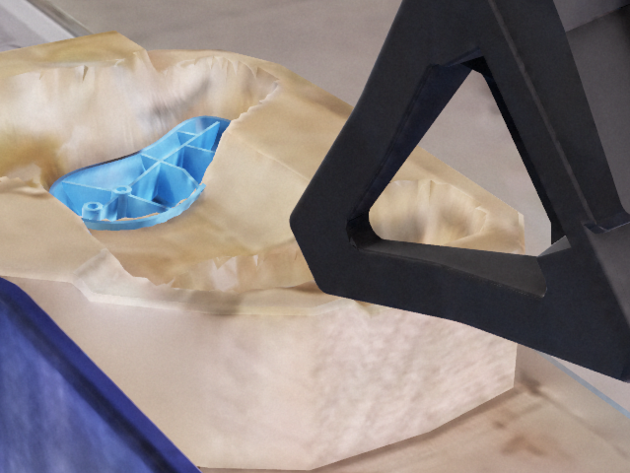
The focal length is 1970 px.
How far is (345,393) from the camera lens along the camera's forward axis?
17.90 inches

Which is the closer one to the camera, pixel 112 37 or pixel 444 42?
pixel 444 42

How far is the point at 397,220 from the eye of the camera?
1.662 feet

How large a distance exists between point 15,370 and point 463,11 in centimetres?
17.8

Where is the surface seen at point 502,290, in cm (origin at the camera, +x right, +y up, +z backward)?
(2.7, -0.8, -28.7)

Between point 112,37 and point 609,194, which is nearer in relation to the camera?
point 609,194

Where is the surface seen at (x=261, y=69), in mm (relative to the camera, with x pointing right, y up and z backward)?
(-15, 48, -566)

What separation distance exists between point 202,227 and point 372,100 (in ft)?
0.713

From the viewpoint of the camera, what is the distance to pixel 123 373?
1.477ft

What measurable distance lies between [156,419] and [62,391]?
0.209ft

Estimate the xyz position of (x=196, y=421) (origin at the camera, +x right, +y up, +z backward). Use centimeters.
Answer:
(-2.7, -4.3, -45.3)

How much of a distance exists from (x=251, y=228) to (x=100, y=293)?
0.245 feet

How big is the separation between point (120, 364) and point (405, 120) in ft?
0.568

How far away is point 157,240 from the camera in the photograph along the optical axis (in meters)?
0.504

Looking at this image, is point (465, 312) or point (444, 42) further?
point (465, 312)

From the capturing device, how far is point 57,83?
54.3 centimetres

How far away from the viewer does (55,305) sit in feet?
1.458

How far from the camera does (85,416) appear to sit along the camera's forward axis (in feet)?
1.267

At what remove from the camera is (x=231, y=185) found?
0.523 m

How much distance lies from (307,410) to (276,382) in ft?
0.033

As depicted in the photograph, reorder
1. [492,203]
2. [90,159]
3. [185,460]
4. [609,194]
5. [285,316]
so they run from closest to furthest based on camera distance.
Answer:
[609,194], [185,460], [285,316], [492,203], [90,159]

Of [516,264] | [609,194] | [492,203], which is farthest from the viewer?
[492,203]

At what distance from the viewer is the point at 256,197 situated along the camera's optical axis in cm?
51.5
